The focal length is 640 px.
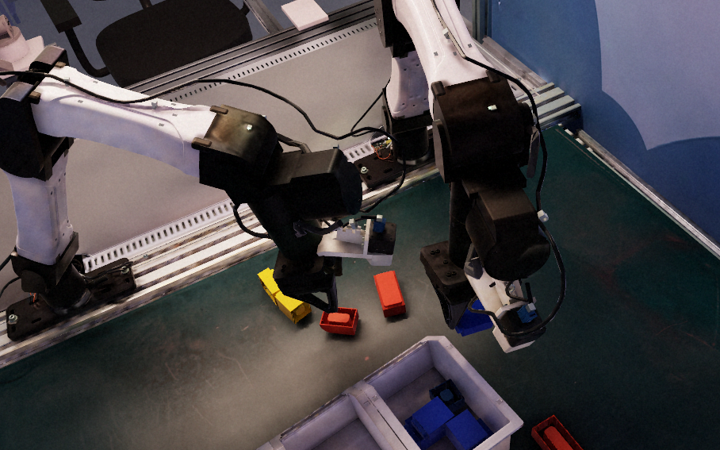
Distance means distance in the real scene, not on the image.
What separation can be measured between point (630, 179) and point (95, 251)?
3.024ft

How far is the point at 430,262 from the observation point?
2.234 feet

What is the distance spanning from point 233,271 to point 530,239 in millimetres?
576

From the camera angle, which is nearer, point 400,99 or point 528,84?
point 400,99

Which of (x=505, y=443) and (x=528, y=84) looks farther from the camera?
(x=528, y=84)

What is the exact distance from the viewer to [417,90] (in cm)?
91.0

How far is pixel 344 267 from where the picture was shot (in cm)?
98.3

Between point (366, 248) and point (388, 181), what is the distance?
1.184 feet

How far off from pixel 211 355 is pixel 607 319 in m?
0.549

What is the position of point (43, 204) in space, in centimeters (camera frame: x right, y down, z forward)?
(-39.1, -2.5, 78.3)

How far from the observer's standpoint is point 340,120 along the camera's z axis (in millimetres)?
1230

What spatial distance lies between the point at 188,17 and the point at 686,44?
5.678 ft

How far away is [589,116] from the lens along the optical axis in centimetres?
115.8

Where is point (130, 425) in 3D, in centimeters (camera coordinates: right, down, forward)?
(-30.7, 26.7, 85.0)

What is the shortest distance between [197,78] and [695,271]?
1.039m

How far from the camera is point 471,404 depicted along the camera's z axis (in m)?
0.790

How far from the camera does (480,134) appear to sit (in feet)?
1.857

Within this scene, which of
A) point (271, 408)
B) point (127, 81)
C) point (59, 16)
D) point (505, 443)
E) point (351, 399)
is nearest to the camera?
point (505, 443)

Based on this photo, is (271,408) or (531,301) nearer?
(531,301)

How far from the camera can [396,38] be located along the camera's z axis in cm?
76.2

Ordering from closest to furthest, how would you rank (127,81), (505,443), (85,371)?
(505,443)
(85,371)
(127,81)

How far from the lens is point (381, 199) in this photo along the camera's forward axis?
2.399 ft

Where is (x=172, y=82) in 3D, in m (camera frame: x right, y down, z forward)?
(-0.413, -0.314, 1.401)
